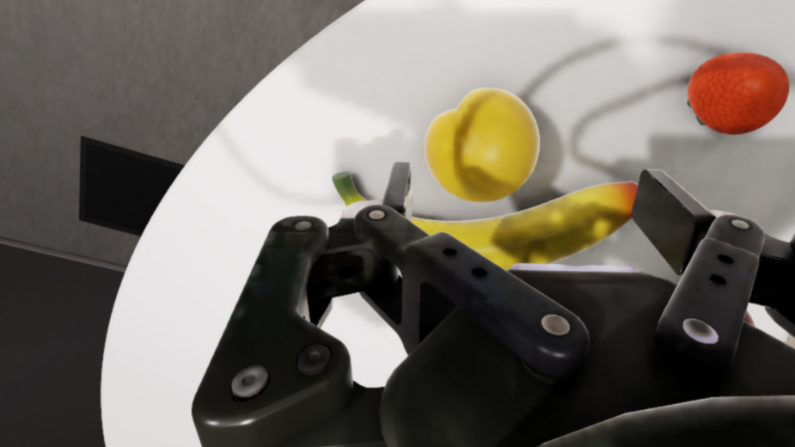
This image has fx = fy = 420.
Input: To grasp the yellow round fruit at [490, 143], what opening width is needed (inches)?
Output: 2.4 in
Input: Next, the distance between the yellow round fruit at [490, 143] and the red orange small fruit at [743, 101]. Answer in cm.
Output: 12.3 cm
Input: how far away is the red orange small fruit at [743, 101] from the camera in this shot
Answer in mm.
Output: 201 mm
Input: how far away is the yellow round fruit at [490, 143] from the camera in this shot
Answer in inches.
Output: 7.9 in
